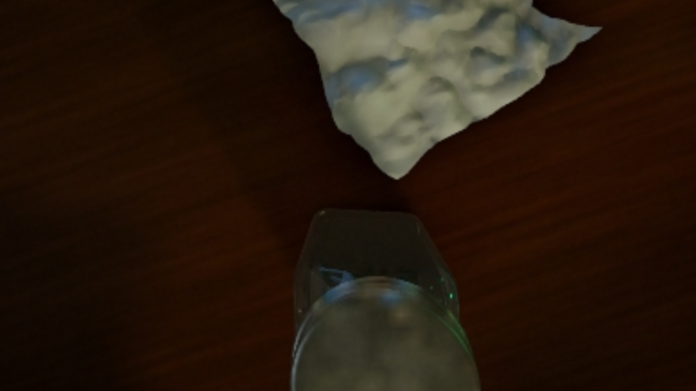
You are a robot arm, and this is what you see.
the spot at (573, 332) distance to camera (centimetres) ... 24.3
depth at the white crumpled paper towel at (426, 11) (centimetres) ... 20.4
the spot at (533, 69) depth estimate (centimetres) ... 21.8
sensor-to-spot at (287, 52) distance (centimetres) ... 22.7
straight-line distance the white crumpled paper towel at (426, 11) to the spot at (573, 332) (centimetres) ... 14.5
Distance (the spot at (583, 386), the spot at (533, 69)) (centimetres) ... 13.4
